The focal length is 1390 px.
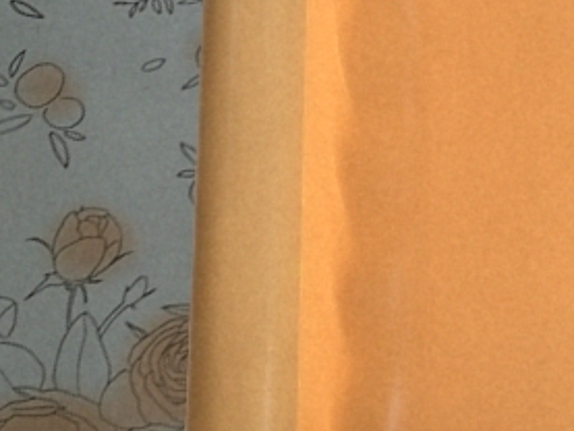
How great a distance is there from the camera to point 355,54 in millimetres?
144

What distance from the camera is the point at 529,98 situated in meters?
0.148

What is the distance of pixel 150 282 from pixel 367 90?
0.197 metres

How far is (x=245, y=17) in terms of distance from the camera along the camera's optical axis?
0.078 meters

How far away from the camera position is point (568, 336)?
0.141 m

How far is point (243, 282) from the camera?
0.242 feet

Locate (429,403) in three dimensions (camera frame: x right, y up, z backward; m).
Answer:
(0.014, -0.019, -0.139)

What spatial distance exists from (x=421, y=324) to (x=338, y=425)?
0.052 ft

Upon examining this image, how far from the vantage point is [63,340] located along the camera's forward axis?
0.331m

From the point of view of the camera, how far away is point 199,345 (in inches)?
2.90

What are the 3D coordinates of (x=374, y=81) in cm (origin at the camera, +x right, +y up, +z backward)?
(0.9, 1.4, -14.6)

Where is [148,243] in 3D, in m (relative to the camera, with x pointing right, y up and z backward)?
(-0.033, -0.007, -0.340)

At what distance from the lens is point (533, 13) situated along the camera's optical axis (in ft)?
0.494

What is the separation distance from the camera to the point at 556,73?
14.9 cm
